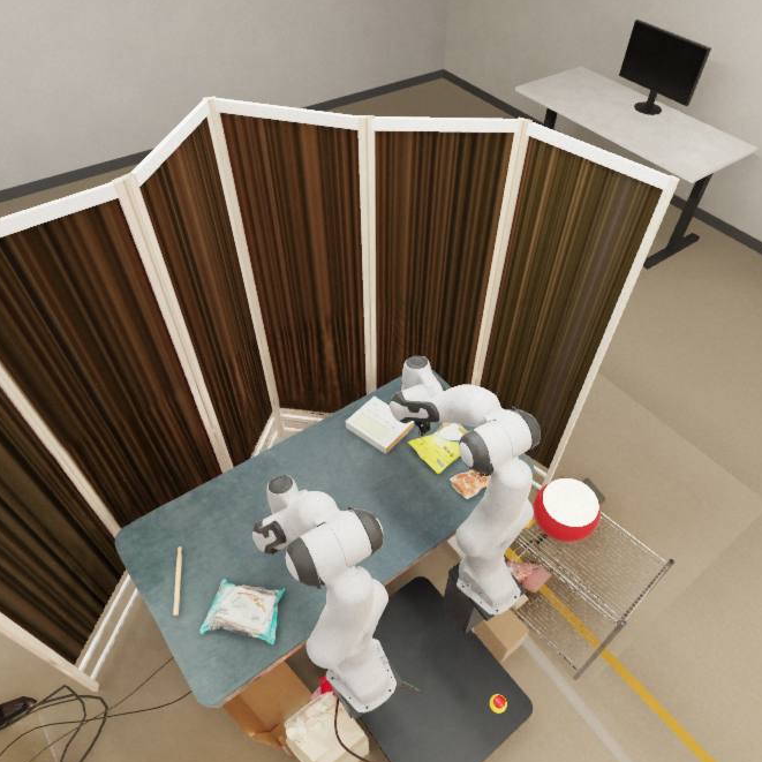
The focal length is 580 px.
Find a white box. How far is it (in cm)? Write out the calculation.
Pixel: (378, 428)
Edge pixels: (358, 410), (401, 439)
Span in pixels = sqrt((401 - 358)^2 + (439 - 410)^2) = 52 px
Actual span ≈ 21.5 cm
Distance = focal length * actual span / span in pixels = 580 * 21.5 / 52 = 239.8 cm
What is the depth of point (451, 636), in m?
2.391
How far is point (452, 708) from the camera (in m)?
2.223
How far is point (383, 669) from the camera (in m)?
1.672
